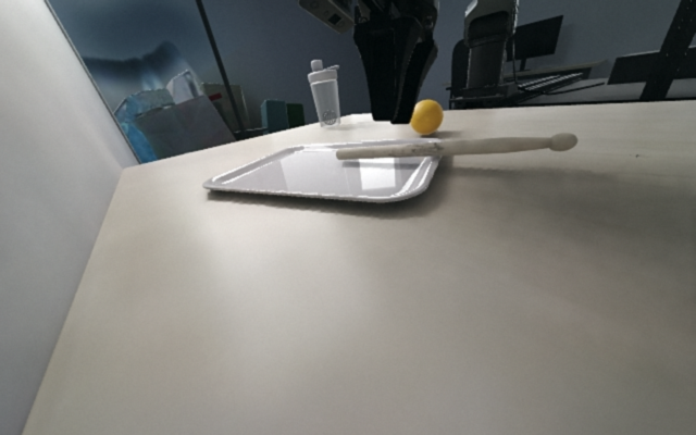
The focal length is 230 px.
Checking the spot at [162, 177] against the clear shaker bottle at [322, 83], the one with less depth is the spot at [162, 177].
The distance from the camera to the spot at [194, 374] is 86 millimeters.
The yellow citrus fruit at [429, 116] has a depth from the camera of 354 millimeters.
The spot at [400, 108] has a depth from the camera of 247 millimeters.
